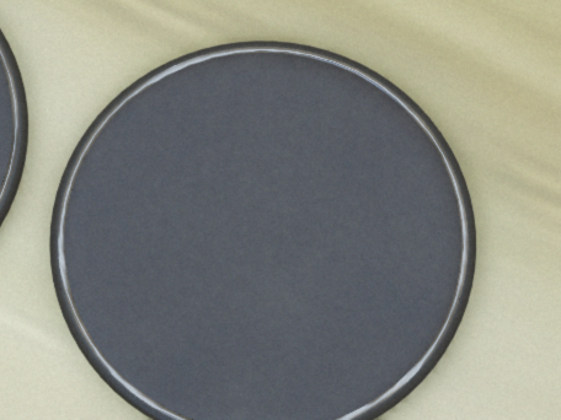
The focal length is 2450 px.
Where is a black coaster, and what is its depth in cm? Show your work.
Position in the image: (347, 285)
Edges: (50, 230), (476, 230)
Span in the image = 476 − 50 = 426 px
Real span ≈ 11.1 cm
Depth = focal length × real span ÷ span in the image = 2450 × 11.1 ÷ 426 = 63.8 cm
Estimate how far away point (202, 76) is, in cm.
65.1
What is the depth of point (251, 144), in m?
0.645
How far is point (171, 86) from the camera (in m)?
0.650
